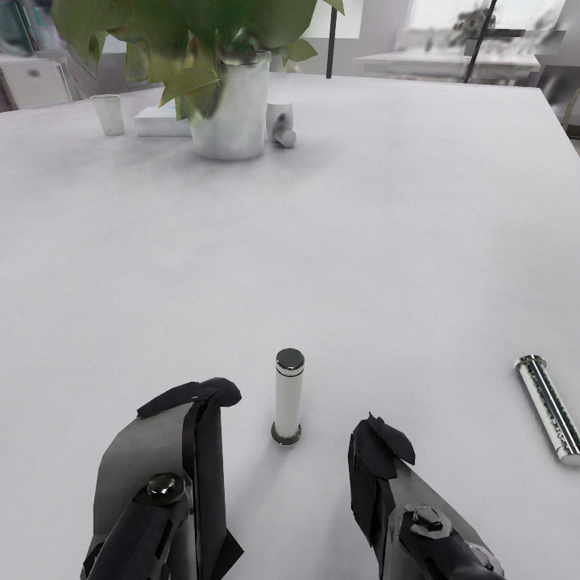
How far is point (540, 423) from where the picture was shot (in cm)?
17.9

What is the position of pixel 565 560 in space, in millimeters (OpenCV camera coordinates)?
(108, 107, 130)

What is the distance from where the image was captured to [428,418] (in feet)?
0.58

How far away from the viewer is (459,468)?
0.516ft

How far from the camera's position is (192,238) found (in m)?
0.33

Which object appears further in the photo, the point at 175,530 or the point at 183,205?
the point at 183,205

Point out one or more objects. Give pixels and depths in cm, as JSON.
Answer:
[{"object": "silver metal pin", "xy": [292, 382], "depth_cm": 13.2}, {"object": "white cup", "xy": [108, 115], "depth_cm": 61.6}]

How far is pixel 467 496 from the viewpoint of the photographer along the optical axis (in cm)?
14.7

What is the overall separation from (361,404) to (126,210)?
1.101 feet

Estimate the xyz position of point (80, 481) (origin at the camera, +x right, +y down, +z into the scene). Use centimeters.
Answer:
(-9.7, 8.8, 14.2)

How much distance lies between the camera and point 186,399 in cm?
8.2

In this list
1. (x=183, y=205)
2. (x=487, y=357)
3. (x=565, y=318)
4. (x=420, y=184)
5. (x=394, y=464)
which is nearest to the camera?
(x=394, y=464)

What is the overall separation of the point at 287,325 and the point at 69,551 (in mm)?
161

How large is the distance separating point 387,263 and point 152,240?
225 mm

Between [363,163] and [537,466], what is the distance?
46.8 centimetres

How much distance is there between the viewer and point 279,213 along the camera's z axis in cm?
38.0

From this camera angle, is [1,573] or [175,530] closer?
[175,530]

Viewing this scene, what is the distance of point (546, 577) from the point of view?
12.5cm
